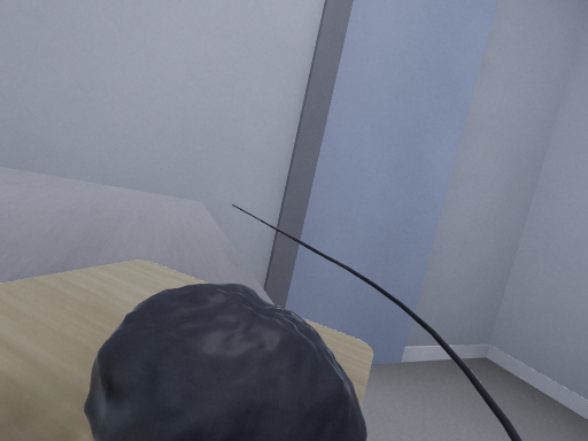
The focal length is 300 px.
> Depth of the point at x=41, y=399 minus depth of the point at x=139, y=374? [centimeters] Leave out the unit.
3.2
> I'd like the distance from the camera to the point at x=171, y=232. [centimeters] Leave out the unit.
41.6
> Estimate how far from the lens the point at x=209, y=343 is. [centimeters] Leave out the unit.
6.9
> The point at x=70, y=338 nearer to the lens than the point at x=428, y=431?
yes
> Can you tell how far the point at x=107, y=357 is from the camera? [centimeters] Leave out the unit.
7.1
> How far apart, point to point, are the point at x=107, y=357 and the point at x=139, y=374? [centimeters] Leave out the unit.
1.1
